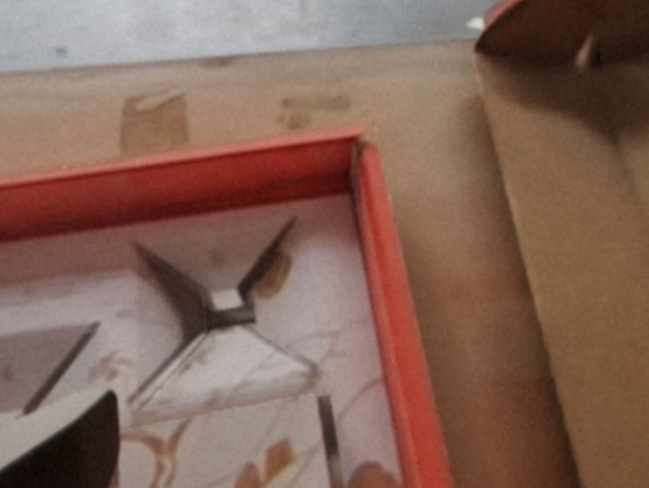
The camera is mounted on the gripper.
(1) Tell which is farther away: the point at (238, 476) or the point at (455, 284).
Solution: The point at (455, 284)
(2) Is it the case that the point at (23, 16) is closer to the camera than the point at (165, 198)?
Solution: Nope
(3) How far back from the lens is the point at (83, 382)?
Solution: 36.5 cm
(4) Please report the distance between the lens and the point at (240, 209).
Solution: 40.5 cm
(5) How far is the point at (307, 294) from where the picture was taken?
Solution: 37.6 cm
(6) What is the direct line distance between the point at (240, 209) and the point at (307, 294)?
Solution: 6.3 cm
